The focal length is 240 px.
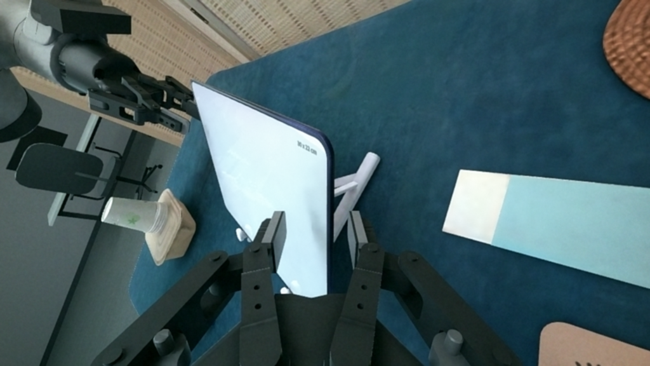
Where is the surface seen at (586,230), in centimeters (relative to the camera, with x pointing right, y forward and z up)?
(19.3, 17.5, -3.5)

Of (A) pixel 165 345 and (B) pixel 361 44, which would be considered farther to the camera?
(B) pixel 361 44

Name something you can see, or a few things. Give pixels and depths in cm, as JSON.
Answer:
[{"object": "beige lidded food box", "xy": [186, 231], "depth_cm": 51.9}, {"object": "white foldable stand", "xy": [351, 195], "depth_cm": 29.5}, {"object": "paper cup", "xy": [127, 215], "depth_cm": 48.6}]

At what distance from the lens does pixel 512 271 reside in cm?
19.7

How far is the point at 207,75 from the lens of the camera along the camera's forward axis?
1041mm

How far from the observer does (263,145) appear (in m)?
0.210

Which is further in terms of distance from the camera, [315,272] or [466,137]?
[466,137]

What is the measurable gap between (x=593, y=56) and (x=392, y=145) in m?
0.183

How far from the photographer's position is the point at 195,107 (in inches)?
14.35

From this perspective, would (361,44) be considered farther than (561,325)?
Yes

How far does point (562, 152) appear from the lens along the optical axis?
198 millimetres

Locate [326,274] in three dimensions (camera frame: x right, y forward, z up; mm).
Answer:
(1, 199, -77)

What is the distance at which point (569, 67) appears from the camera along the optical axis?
211 mm

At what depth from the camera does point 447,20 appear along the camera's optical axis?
29.9 centimetres

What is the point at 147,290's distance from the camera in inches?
23.94

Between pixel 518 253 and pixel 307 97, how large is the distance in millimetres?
367

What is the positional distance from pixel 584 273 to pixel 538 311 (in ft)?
0.138

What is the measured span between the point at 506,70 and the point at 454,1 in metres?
0.130
